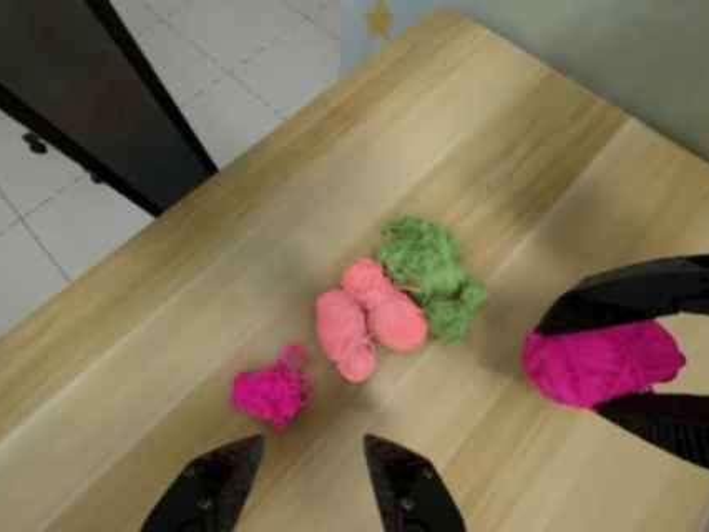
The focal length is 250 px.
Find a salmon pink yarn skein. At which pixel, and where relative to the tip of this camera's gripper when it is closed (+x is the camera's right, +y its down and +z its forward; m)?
(341,318), offset (0.015, -0.072, 0.055)

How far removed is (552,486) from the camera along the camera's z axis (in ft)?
0.84

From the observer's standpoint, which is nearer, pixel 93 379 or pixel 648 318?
pixel 648 318

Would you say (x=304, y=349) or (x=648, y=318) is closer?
(x=648, y=318)

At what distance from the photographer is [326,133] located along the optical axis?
0.34m

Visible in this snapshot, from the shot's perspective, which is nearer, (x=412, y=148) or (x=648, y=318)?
(x=648, y=318)

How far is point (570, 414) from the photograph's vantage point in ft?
0.91

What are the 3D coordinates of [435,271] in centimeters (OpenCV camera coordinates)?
(7.7, 0.5, 26.4)

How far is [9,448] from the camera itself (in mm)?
201

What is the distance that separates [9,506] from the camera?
19.0 cm

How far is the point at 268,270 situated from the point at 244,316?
0.06 metres

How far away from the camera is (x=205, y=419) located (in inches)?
9.07

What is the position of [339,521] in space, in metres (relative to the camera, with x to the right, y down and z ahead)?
(-0.017, 0.228, 0.225)

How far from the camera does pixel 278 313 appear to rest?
26.6 centimetres

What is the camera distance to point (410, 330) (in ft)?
0.79

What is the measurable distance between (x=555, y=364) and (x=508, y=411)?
10.8 centimetres

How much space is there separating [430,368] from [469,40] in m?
0.49

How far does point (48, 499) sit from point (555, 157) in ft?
2.19

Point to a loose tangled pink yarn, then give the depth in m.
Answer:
[269, 399], 0.219 m
